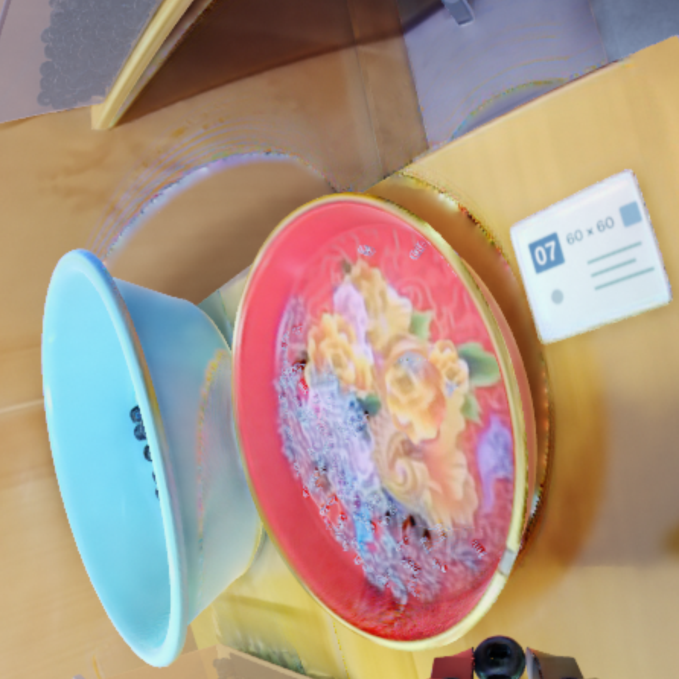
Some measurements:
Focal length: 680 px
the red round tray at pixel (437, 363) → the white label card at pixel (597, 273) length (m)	0.09
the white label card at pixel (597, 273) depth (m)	0.23
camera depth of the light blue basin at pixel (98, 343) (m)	0.58
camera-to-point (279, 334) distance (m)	0.40
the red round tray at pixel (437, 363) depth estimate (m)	0.30
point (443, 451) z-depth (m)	0.30
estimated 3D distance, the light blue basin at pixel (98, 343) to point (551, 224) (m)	0.44
